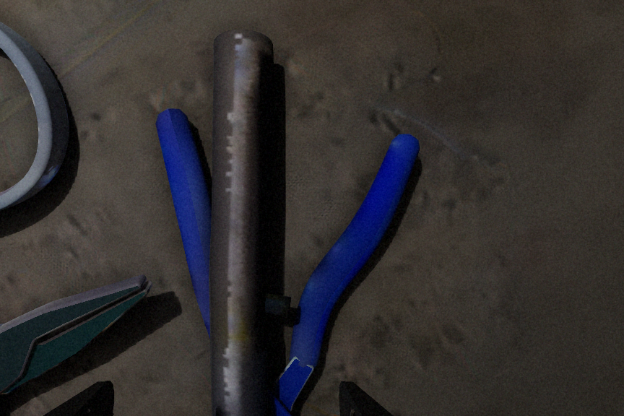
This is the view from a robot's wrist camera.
Prompt: What direction, left or right, puts the gripper in line with the green handled needle nose pliers near column 42, row 339?
Response: left

Prompt: From the tips of the fingers, how far is it to the spot at column 601, row 393?
Response: 174 millimeters

Prompt: Within 10 millimeters, is the end effector aimed at the long grey rod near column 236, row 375?
Response: no

Prompt: From the jaws, how far left or right is the blue handled pliers near column 399, row 165?
Response: right by 49 millimeters

Prompt: How far off are the gripper fingertips from the spot at column 94, row 126?
Response: 95 millimeters

Prompt: What is the fingertip distance to the spot at column 59, row 359?
Response: 75 millimeters

Prompt: How far does the TCP still need to travel forward to reach the level of the long grey rod?
Response: 40 millimeters

